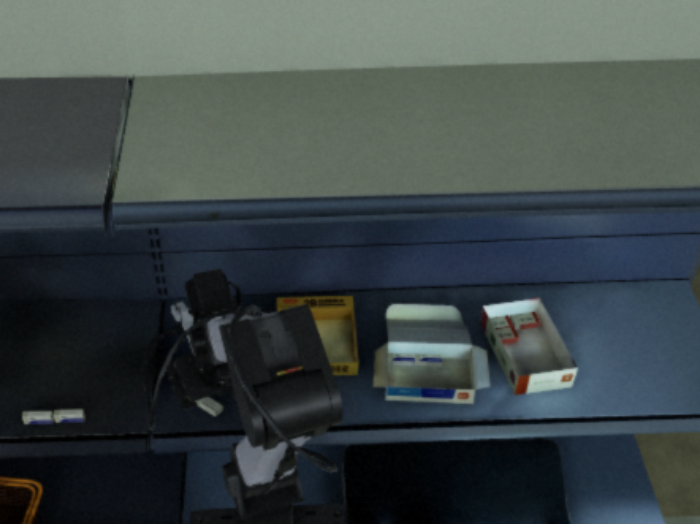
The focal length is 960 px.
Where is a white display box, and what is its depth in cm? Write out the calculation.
Position in the image: (456, 377)
Endpoints: (375, 351), (487, 355)
Span in the image = √((487 - 375)² + (355 - 351)²) = 112 px
Actual span ≈ 17.3 cm
Distance = focal length · actual span / span in the image = 960 · 17.3 / 112 = 148.3 cm
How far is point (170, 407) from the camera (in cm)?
143.1
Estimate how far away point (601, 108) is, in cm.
126.0
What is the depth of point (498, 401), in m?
1.457
